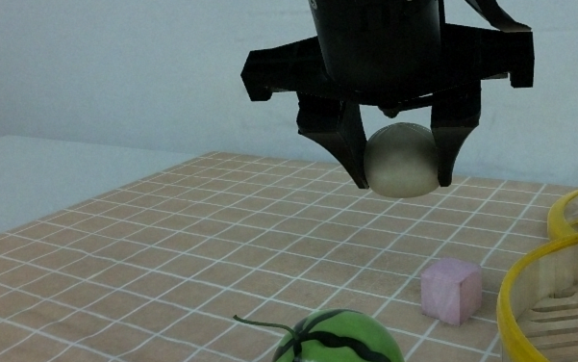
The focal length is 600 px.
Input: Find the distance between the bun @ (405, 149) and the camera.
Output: 12.8 inches or so.
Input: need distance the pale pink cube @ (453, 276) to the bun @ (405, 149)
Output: Straight line: 5.9 inches.
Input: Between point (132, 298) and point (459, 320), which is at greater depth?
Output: Point (132, 298) is more distant.
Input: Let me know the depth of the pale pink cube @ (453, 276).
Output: Approximately 17.0 inches.
